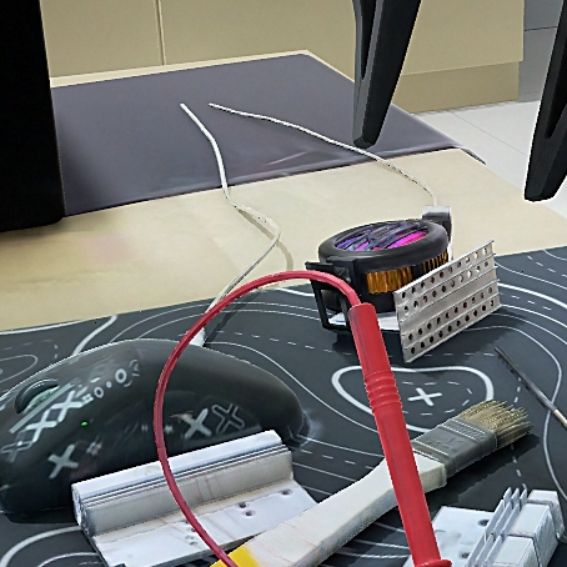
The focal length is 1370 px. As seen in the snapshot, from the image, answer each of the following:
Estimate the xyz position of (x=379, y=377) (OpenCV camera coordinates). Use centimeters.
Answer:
(2.5, 2.5, 35.9)

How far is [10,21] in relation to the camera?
73.2 cm

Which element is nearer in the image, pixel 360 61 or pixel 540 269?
pixel 360 61

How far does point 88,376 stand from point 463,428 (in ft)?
0.458

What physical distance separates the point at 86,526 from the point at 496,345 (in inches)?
8.52

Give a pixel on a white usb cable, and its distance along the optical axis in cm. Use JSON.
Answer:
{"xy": [225, 290], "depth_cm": 65.1}

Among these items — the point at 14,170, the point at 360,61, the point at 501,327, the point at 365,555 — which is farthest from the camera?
the point at 14,170

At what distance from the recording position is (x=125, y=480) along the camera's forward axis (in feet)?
1.556

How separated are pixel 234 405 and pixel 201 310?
0.146 metres

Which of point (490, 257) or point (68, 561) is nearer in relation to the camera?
point (68, 561)

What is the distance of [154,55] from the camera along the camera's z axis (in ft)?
6.833

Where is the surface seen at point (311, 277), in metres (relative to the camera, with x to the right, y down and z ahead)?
(0.008, -0.002, 0.384)

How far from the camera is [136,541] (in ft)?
1.509

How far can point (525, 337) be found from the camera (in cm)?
60.6

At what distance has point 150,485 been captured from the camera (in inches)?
18.66

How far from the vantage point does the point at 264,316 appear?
64.3cm

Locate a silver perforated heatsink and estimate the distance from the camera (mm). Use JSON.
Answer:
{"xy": [472, 284], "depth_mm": 620}

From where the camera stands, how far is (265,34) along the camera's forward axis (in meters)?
2.121

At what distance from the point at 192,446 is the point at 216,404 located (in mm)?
18

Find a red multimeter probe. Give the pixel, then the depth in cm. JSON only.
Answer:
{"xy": [412, 506], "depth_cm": 34.5}
